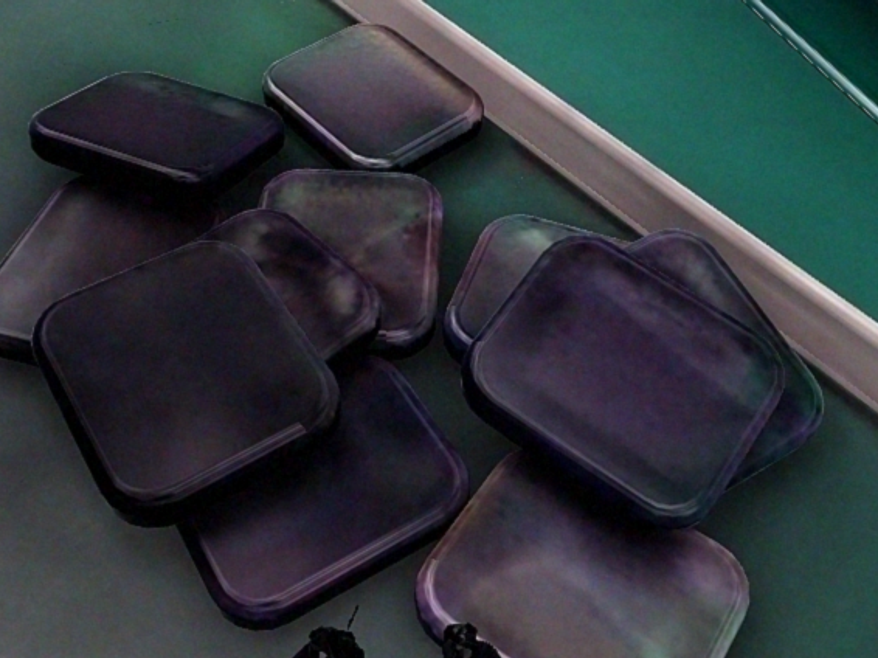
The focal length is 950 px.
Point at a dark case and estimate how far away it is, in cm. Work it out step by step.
Position in the image: (224, 371)
Opposite edges: (73, 434), (296, 322)
Apparent size = √((296 - 73)² + (434 - 322)²) = 250 px
Physical size ≈ 3.7 cm
Depth = focal length · physical size / apparent size = 950 · 3.7 / 250 = 14.1 cm
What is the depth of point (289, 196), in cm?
19.4
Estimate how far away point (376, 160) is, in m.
0.20
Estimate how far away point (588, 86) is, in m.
0.23
